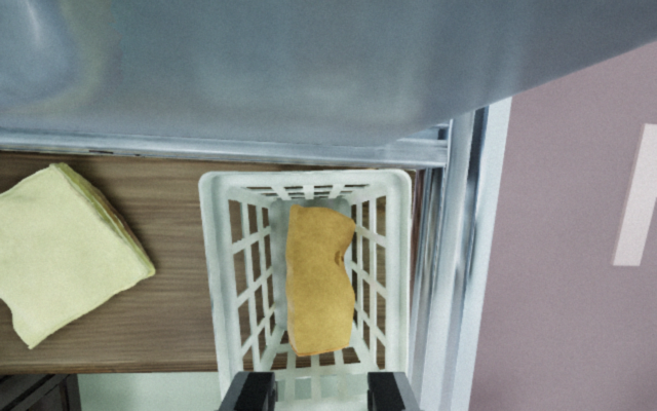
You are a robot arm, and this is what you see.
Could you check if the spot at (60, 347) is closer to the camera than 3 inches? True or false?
False
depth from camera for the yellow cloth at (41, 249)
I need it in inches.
About 6.1 inches
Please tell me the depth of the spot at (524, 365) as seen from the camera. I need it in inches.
About 14.6 inches
